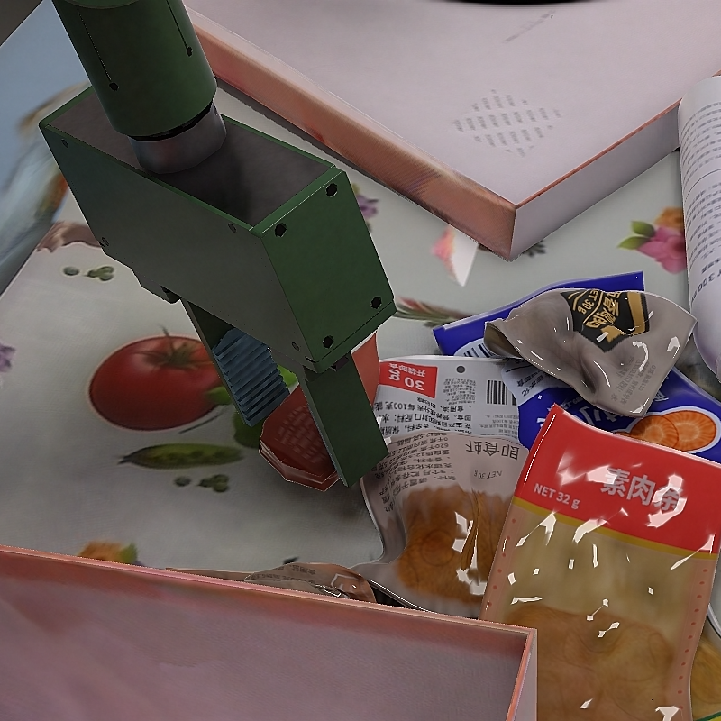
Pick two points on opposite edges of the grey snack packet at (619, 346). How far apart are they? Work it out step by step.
Physical size ≈ 7.4 cm
Endpoints: (530, 300), (669, 372)
Size in the image = √((669 - 530)² + (372 - 300)²) = 157 px
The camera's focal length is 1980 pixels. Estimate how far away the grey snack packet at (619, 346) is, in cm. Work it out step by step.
Depth = focal length × physical size / size in the image = 1980 × 7.4 / 157 = 93.3 cm
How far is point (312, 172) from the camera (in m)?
0.73
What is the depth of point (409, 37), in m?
1.15
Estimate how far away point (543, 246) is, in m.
1.01
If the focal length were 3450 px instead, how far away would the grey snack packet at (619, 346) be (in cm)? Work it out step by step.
Depth = focal length × physical size / size in the image = 3450 × 7.4 / 157 = 162.6 cm
